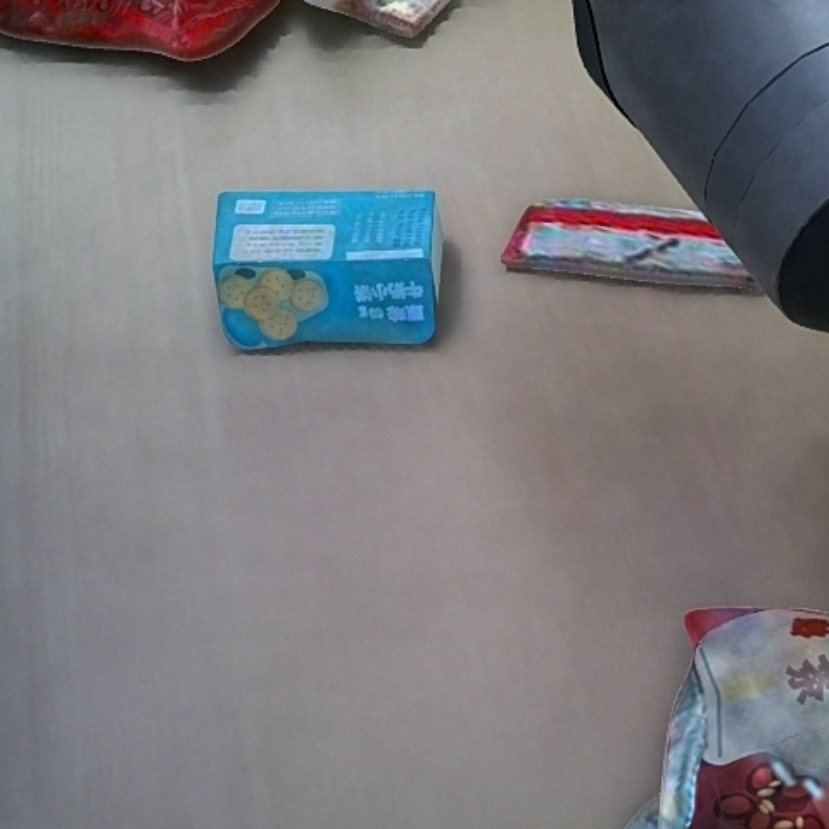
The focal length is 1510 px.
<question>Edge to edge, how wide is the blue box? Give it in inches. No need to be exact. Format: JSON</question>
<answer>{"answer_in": 5}</answer>
